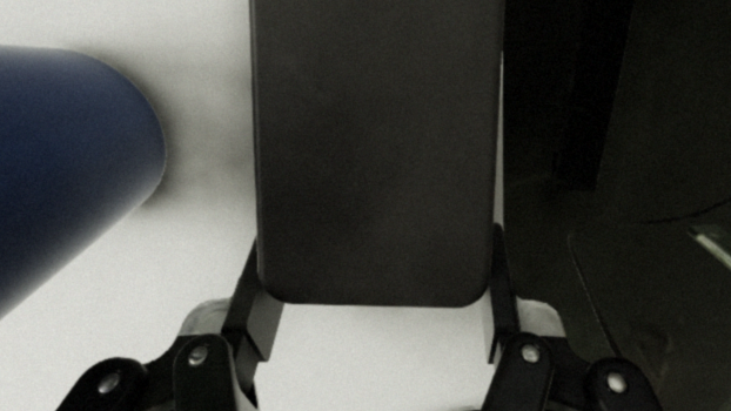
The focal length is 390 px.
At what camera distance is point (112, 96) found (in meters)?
0.119

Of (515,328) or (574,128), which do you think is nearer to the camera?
(515,328)

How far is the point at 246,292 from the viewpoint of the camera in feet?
0.389

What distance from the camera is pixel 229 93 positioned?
13.1cm

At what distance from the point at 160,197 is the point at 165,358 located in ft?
0.199

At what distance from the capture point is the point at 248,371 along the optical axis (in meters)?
0.118

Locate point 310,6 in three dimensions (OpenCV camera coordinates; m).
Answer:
(-0.013, -0.052, 0.097)

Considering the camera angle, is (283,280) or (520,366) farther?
(283,280)

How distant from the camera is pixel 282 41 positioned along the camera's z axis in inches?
3.95

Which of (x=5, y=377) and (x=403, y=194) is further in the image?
(x=5, y=377)

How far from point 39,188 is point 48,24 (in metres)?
0.070

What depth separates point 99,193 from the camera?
0.111 m

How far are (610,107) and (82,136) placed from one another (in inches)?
27.82

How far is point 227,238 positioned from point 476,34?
114mm

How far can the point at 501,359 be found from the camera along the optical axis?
0.307 feet

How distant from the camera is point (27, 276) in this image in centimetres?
9.6

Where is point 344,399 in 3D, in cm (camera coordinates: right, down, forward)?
(-0.5, 8.2, 18.3)
